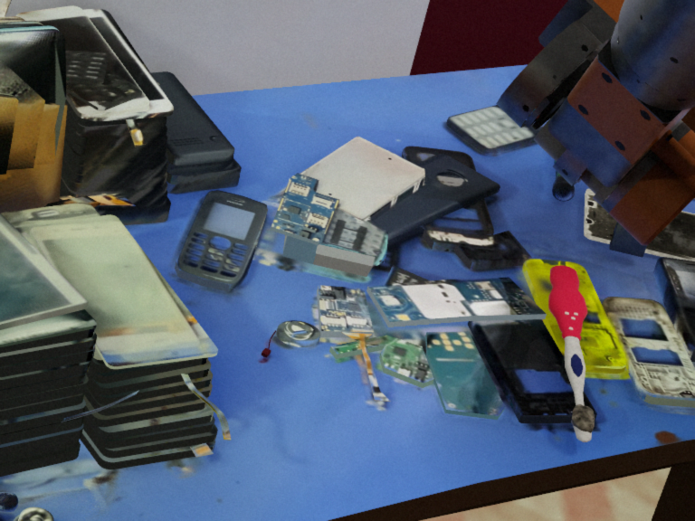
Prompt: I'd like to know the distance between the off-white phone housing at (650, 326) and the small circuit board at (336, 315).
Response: Somewhere around 21 cm.

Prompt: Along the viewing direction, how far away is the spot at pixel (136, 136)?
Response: About 151 cm.

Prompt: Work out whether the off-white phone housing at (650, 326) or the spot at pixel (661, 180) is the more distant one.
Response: The off-white phone housing at (650, 326) is farther.

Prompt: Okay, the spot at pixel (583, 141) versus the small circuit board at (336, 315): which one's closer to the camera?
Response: The spot at pixel (583, 141) is closer.

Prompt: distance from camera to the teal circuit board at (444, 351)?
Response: About 150 cm from the camera.

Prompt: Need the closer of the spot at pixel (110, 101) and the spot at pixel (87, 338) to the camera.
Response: The spot at pixel (87, 338) is nearer the lens.

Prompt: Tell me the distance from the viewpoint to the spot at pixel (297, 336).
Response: The spot at pixel (297, 336) sits about 147 cm away.

